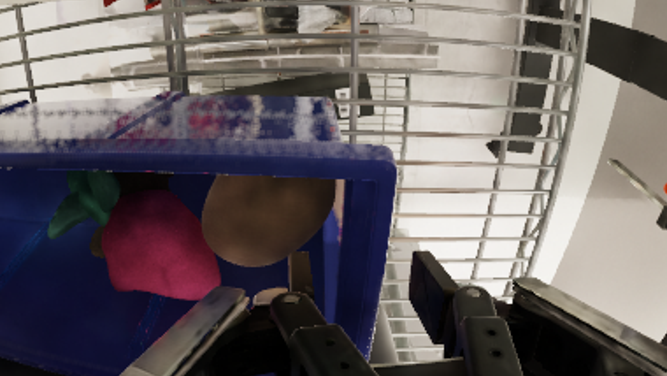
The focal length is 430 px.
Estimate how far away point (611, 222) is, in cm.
105.7
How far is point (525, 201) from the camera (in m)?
1.061
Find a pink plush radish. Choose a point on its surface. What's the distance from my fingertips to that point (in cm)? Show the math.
Where the fingertips would meet: pixel (358, 273), depth ~ 16.9 cm
Pink plush radish: pixel (181, 266), depth ~ 23.0 cm
Forward = object depth - fingertip depth = 23.0 - 16.9 = 6.1 cm
Right of the fingertips ~ -8.5 cm
Down from the fingertips ~ 0.7 cm
Straight-line distance = sqrt(forward**2 + right**2 + down**2) = sqrt(6.1**2 + (-8.5)**2 + 0.7**2) = 10.5 cm
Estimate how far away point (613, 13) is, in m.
0.779
